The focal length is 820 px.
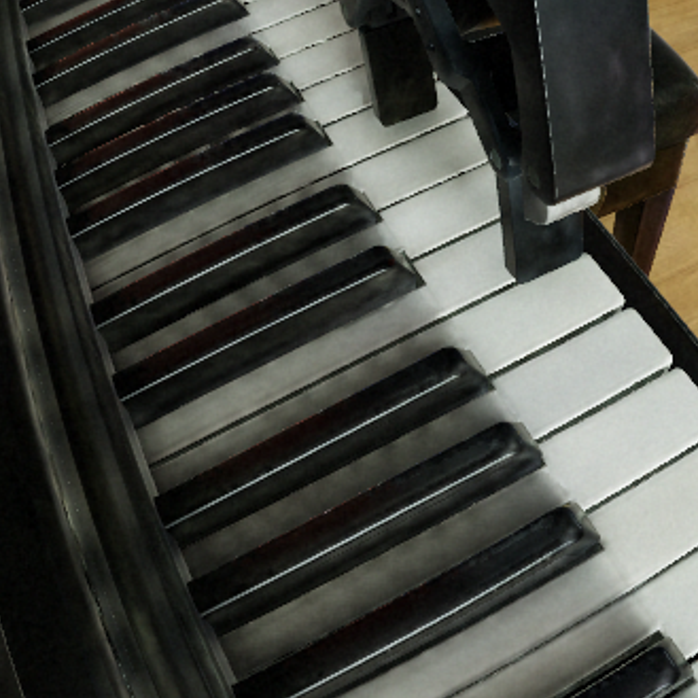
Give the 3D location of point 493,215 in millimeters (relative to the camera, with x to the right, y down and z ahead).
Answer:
(45, -42, 254)

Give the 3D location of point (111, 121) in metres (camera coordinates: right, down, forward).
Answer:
(-0.094, -0.085, 0.301)

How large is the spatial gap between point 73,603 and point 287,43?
0.249 m

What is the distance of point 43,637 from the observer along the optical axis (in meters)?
0.125

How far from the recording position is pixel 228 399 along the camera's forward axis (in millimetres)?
237

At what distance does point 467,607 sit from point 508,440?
0.144ft

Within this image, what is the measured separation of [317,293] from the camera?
9.40 inches

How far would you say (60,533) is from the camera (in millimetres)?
142

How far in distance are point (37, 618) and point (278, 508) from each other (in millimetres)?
97

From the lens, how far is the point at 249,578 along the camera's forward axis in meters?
0.197

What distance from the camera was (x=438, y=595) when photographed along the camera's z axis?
186 mm

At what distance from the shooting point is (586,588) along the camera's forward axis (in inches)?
7.50

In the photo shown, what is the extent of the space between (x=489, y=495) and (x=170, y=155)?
171mm

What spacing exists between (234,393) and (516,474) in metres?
0.084

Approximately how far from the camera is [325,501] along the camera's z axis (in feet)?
0.708

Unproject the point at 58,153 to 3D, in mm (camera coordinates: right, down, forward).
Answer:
(-115, -73, 301)

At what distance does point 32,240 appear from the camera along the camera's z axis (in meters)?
0.242
